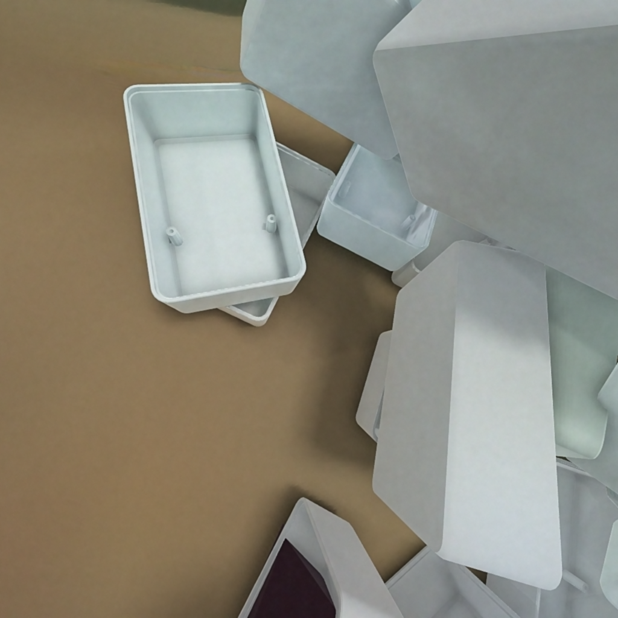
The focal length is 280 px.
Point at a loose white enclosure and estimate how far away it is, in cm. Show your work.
Location: (233, 250)
Opposite edges: (199, 83), (232, 304)
Size in pixels = sqrt((232 - 199)**2 + (304 - 83)**2) = 223 px
Actual size ~ 9.3 cm
Distance = focal length * actual size / size in pixels = 280 * 9.3 / 223 = 11.7 cm
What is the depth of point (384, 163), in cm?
18.3
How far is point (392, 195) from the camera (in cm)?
17.5
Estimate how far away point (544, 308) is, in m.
0.081
